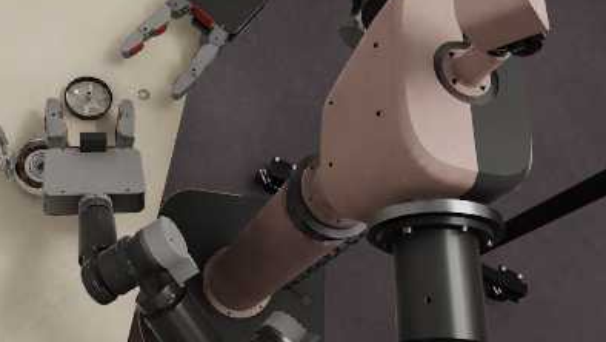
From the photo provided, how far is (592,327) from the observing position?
2.386m

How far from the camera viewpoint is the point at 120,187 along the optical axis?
93.4 centimetres

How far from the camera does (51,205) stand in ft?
2.968

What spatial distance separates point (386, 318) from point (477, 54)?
4.863 feet

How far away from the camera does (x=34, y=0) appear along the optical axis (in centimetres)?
122.9

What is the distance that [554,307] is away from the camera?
2.362m

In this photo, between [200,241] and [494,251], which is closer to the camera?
[200,241]

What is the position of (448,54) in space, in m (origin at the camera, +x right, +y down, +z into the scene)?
(0.180, -0.144, 0.816)

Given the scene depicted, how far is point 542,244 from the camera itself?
245.4cm

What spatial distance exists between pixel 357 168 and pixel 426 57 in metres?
0.167

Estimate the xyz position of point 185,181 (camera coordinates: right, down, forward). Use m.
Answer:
(-0.374, 0.032, 2.055)

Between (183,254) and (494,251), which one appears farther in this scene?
(494,251)

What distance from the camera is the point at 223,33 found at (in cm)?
121.4

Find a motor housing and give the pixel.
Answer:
(25, 156)

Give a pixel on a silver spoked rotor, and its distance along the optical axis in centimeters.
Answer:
(89, 99), 117.2 centimeters

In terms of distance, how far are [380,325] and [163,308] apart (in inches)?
55.04

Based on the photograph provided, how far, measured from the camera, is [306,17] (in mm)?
2493

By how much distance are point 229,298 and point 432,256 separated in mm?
936

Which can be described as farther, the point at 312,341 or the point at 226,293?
the point at 226,293
